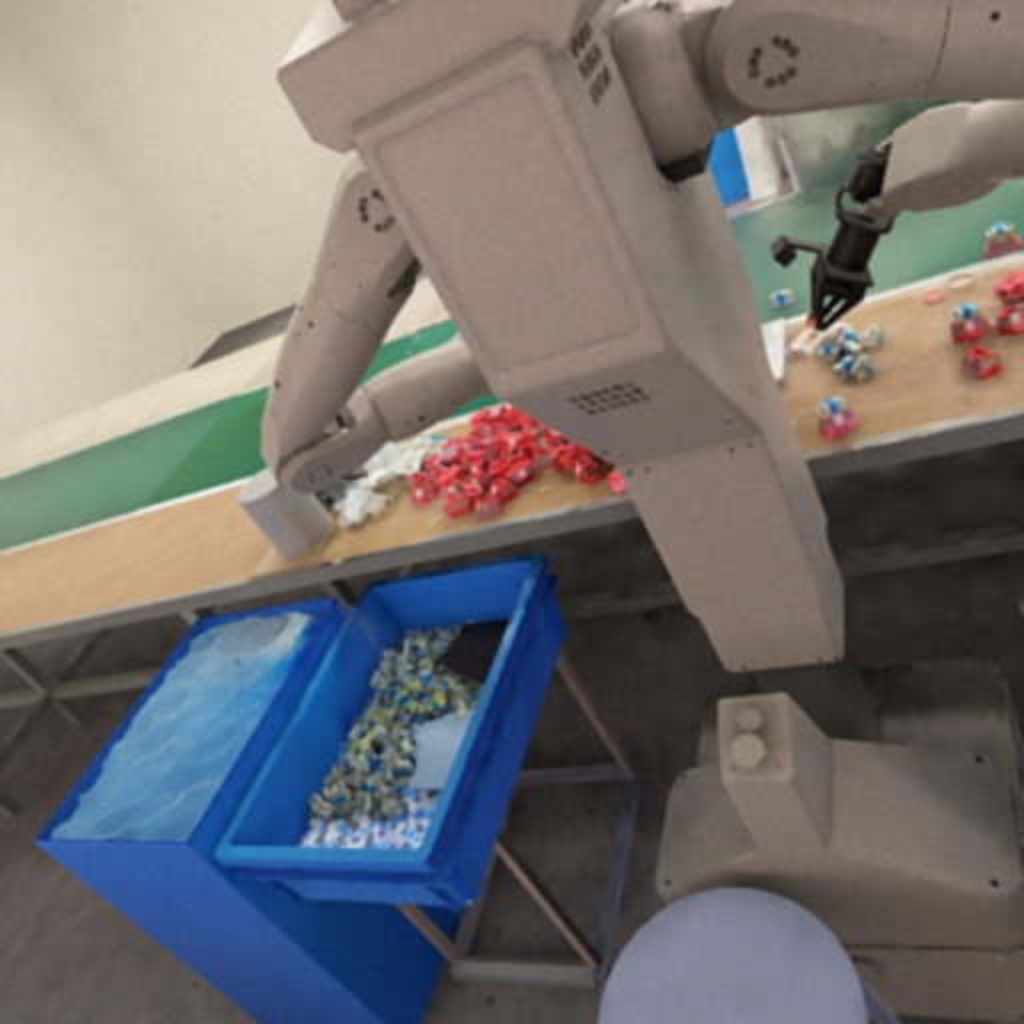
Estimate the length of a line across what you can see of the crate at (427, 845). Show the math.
Real size ≈ 60.0 cm
Edges: (340, 899), (450, 568)
Apparent size = √((450 − 340)² + (899 − 568)²) = 349 px
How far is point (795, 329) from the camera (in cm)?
160.5
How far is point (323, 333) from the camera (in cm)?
111.7
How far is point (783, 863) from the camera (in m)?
1.179
